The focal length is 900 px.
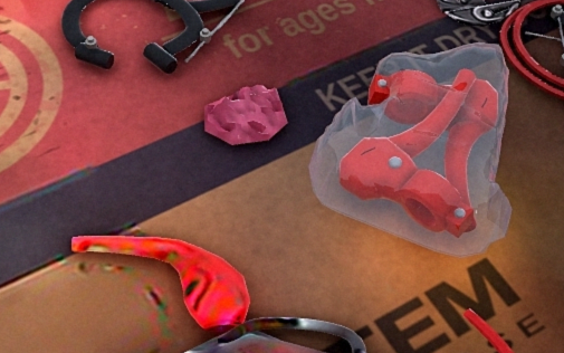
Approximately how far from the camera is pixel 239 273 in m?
0.53

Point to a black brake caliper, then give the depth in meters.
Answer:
[70, 22], 0.655 meters

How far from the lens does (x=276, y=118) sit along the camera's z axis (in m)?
0.61

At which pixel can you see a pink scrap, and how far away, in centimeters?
[265,118], 61.3 centimeters

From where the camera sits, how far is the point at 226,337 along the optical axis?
49.0 centimetres

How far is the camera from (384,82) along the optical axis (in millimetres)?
604

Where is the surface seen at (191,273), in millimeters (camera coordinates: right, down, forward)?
(-52, 56, 521)

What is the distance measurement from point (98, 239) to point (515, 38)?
0.35 metres

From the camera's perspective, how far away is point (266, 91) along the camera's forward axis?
627 mm

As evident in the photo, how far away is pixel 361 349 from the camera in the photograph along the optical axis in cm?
50.4

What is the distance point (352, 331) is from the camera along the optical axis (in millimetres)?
519

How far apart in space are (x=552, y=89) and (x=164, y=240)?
30.5 centimetres

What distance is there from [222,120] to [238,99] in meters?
0.02

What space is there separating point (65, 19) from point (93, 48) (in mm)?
43

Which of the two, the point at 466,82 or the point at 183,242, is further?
the point at 466,82

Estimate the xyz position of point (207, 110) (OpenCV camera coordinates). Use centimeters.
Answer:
(-5.1, -4.5, 61.3)

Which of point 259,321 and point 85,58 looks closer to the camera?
point 259,321

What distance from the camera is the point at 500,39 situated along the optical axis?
685 millimetres
